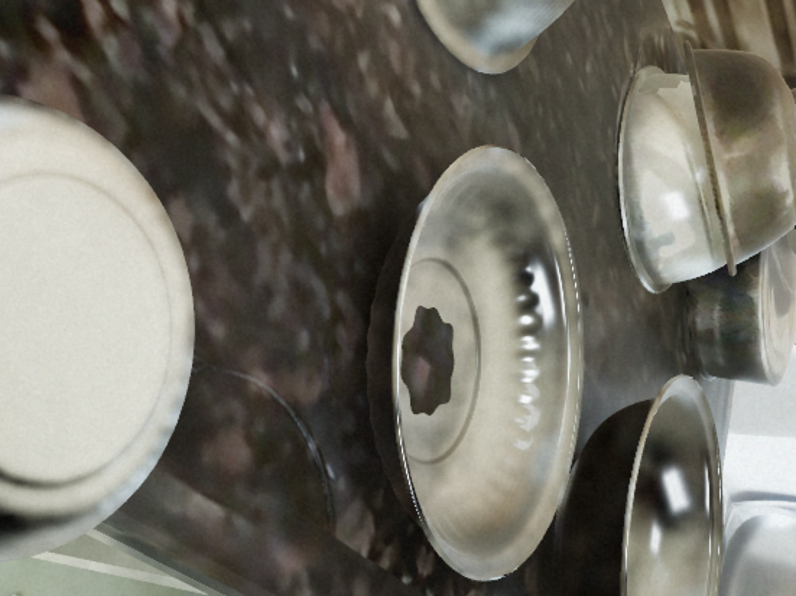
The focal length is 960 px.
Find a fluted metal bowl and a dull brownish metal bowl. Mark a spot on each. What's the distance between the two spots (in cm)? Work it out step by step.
Fluted metal bowl: pixel (486, 466), depth: about 43.3 cm
Dull brownish metal bowl: pixel (754, 104), depth: about 57.9 cm
Difference across the image: about 27.2 cm
Depth difference = 57.9 - 43.3 = 14.6 cm
Total distance = sqrt(difference across the image^2 + depth difference^2) = sqrt(27.2^2 + 14.6^2) = 30.9 cm
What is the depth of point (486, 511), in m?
0.418
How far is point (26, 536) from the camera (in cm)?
19.8
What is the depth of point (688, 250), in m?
0.609
